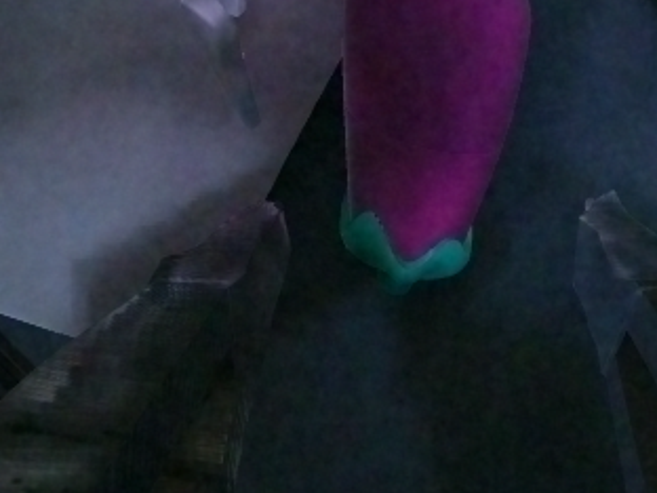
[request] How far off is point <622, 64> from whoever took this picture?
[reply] 11.1cm
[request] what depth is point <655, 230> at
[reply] 11.5cm
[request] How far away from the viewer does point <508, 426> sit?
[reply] 14.0cm
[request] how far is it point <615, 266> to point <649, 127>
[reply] 4.7cm
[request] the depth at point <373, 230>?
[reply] 11.6cm
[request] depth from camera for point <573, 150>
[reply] 11.9cm
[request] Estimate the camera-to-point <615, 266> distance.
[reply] 8.2cm
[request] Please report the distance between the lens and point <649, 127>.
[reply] 11.1cm
